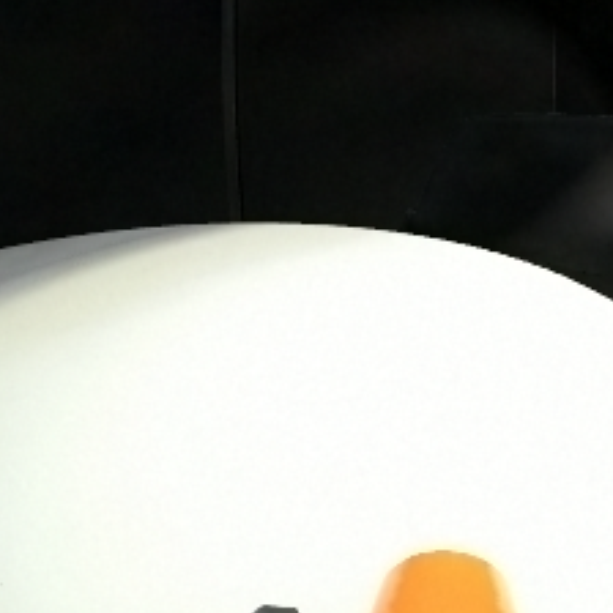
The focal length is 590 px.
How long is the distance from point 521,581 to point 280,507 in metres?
0.080

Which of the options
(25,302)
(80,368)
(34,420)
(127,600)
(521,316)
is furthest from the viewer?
(25,302)

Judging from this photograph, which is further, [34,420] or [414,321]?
[414,321]

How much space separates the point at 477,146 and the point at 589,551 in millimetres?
995

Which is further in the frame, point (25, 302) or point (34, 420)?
point (25, 302)

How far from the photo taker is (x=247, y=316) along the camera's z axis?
38.1cm

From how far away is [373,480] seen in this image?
0.195m

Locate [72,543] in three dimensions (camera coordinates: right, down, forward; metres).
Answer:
(-0.079, 0.074, 0.173)

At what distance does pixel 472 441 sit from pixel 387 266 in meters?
0.280

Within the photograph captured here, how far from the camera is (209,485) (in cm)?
20.1

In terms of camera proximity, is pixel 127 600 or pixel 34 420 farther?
pixel 34 420

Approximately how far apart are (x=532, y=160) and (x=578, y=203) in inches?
5.35

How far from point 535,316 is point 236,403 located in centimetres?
19.0

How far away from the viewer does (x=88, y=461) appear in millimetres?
222

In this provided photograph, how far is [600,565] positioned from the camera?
0.137 metres

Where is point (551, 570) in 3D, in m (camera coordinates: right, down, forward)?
(0.064, 0.073, 0.140)

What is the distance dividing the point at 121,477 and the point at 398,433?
0.107m

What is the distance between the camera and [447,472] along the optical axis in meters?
0.194

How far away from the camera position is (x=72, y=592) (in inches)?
5.95

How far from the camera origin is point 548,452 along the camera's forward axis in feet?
0.643

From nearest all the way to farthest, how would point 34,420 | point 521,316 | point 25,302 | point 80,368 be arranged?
point 34,420 → point 80,368 → point 521,316 → point 25,302

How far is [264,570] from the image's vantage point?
0.157 metres

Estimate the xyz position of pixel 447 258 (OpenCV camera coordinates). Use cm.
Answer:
(12.0, -4.1, 49.4)
